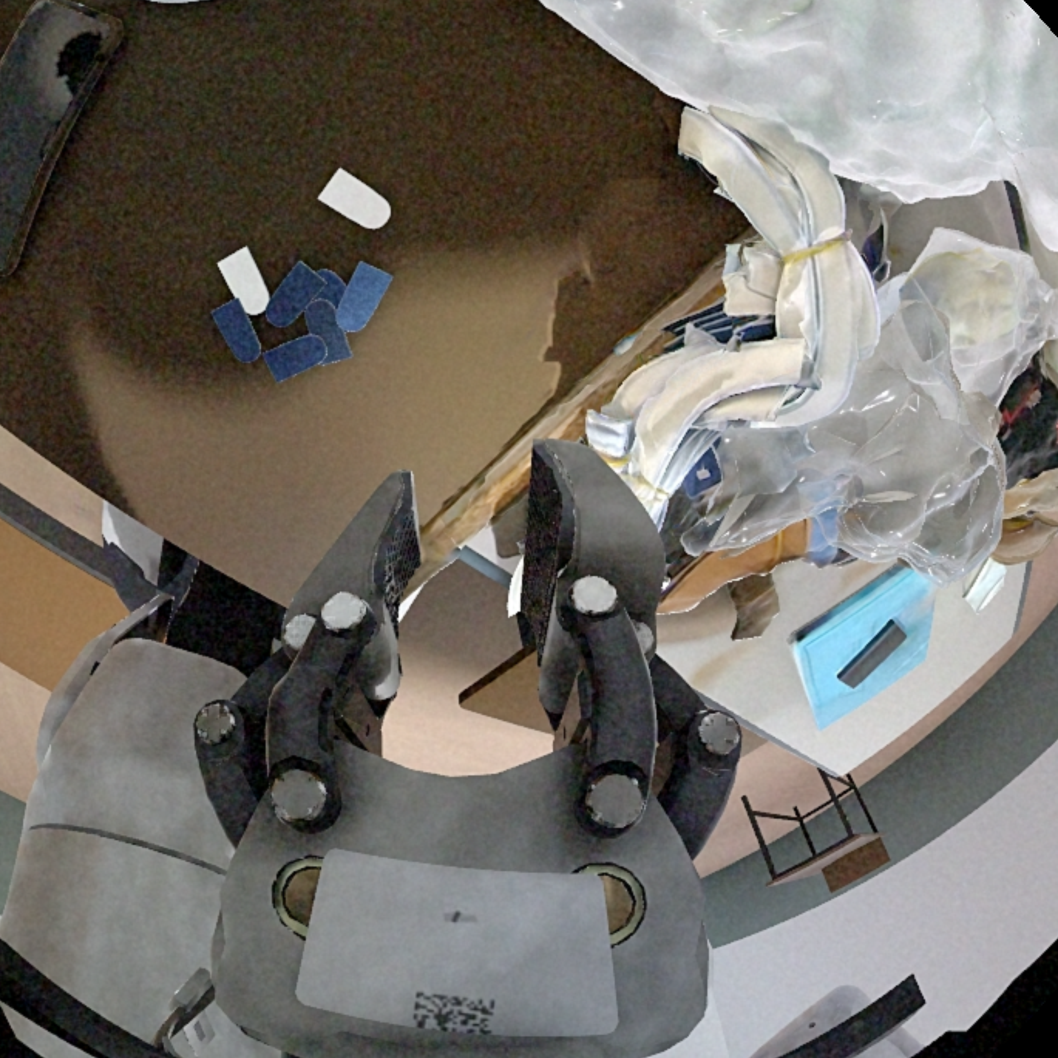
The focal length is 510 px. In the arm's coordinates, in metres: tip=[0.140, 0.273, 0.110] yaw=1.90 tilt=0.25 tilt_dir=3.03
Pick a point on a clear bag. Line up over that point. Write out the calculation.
Clear bag: pixel (898, 417)
Spot straight below the gripper: (447, 323)
Error right in the picture ~ 0.235 m
Error up in the picture ~ -0.012 m
Picture right, in the arm's axes = (cos(yaw), sin(yaw)) = (cos(1.90), sin(1.90)) = (-0.323, 0.946)
Picture up, in the arm's axes = (-sin(yaw), cos(yaw)) = (-0.946, -0.323)
Move = error right * picture right + error up * picture up = 0.235 * (-0.323, 0.946) + (-0.012) * (-0.946, -0.323) = (-0.065, 0.226) m
Target = tip + move = (0.140, 0.273) + (-0.065, 0.226) = (0.075, 0.499) m
Length of the move = sqrt((-0.065)**2 + 0.226**2) = 0.235 m
Already lined up (within 0.02 m)? 0.235 >= 0.02, so no
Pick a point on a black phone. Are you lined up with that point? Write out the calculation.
Black phone: pixel (2, 218)
Spot straight below the gripper: (447, 323)
Error right in the picture ~ -0.264 m
Error up in the picture ~ 0.115 m
Picture right, in the arm's axes = (cos(yaw), sin(yaw)) = (cos(1.90), sin(1.90)) = (-0.323, 0.946)
Picture up, in the arm's axes = (-sin(yaw), cos(yaw)) = (-0.946, -0.323)
Move = error right * picture right + error up * picture up = -0.264 * (-0.323, 0.946) + 0.115 * (-0.946, -0.323) = (-0.024, -0.287) m
Target = tip + move = (0.140, 0.273) + (-0.024, -0.287) = (0.116, -0.014) m
Length of the move = sqrt((-0.024)**2 + (-0.287)**2) = 0.288 m
Lined up (within 0.02 m)? 0.288 >= 0.02, so no
